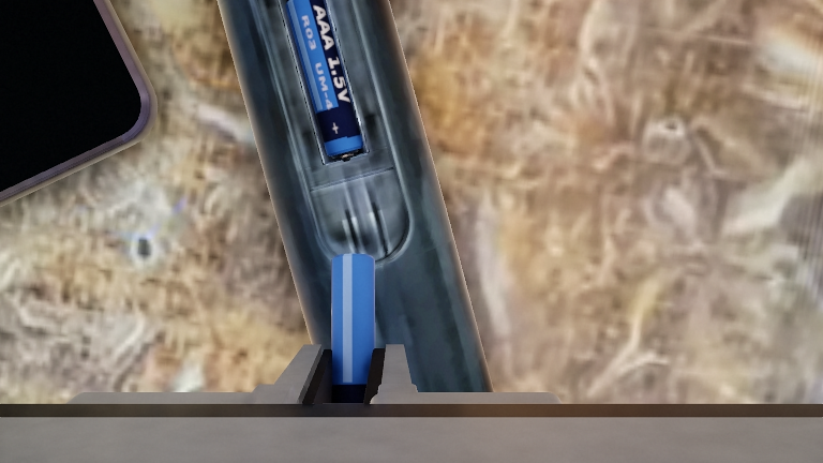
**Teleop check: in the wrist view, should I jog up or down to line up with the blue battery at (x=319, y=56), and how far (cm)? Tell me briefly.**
Just 8 centimetres up.

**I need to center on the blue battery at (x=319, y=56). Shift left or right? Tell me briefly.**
From what I can see, left.

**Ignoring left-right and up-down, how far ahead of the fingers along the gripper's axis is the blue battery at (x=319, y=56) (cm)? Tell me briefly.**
3 centimetres in the pointing direction.

